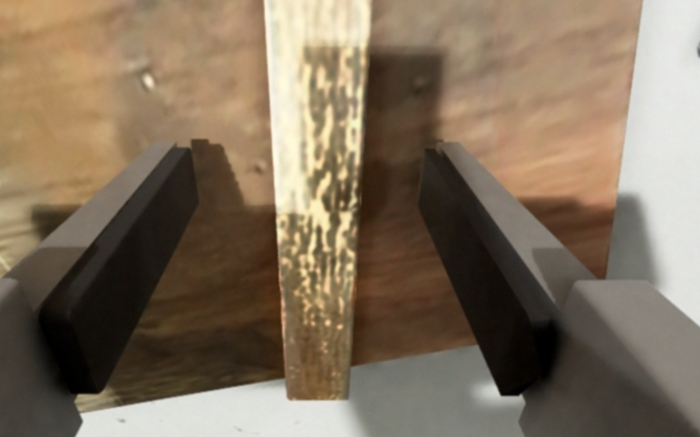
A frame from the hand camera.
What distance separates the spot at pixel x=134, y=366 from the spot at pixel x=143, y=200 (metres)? The distance is about 0.097 metres.
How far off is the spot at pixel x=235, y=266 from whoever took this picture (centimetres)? Depth: 11.2 centimetres.
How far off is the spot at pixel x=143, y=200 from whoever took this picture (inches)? Approximately 2.2 inches.
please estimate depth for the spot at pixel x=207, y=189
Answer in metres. 0.100 metres, roughly.
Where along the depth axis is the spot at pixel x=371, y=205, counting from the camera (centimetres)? 10.6 centimetres from the camera.
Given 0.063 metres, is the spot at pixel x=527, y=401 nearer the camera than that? Yes
